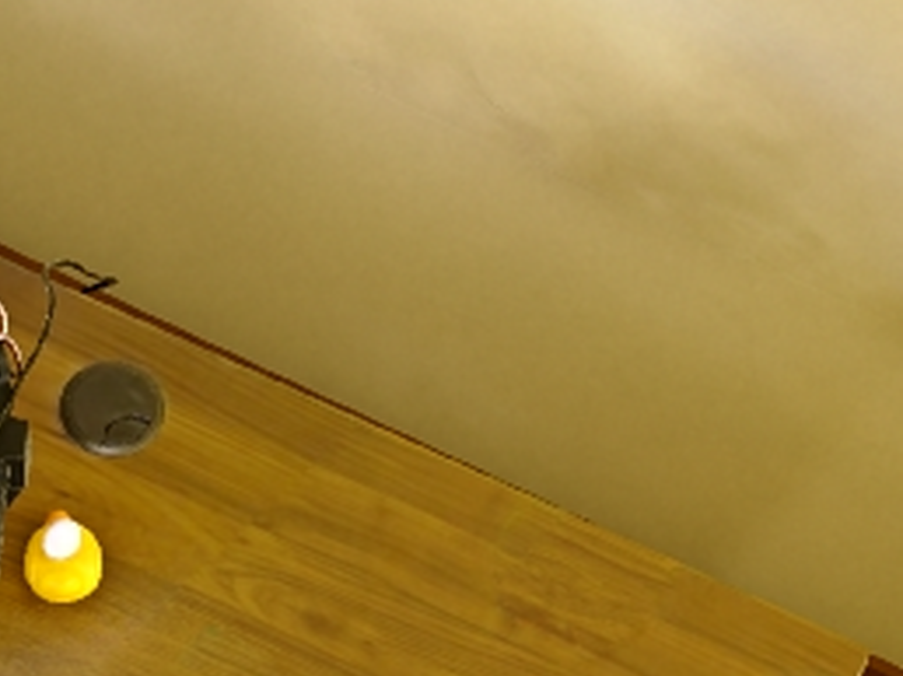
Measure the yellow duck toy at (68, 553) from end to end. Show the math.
Real size ≈ 5.3 cm
Opposite edges: (35, 588), (90, 532)
Size in the image = √((90 - 35)² + (588 - 532)²) = 78 px
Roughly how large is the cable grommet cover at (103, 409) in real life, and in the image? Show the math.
Real size ≈ 7.0 cm
Opposite edges: (60, 409), (164, 409)
Size in the image = 164 - 60 = 104 px
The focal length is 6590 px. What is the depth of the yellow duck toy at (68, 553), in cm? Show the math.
Distance from the camera = focal length · real size / size in the image = 6590 · 5.3 / 78 = 447.8 cm
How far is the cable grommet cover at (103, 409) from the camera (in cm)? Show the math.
Distance from the camera = focal length · real size / size in the image = 6590 · 7.0 / 104 = 443.6 cm
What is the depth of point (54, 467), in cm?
441.1
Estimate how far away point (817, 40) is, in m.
4.664
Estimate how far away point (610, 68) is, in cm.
485.0
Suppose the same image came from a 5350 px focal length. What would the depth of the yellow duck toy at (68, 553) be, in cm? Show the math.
Distance from the camera = focal length · real size / size in the image = 5350 · 5.3 / 78 = 363.5 cm
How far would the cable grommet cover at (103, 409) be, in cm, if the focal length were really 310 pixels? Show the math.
Distance from the camera = focal length · real size / size in the image = 310 · 7.0 / 104 = 20.9 cm
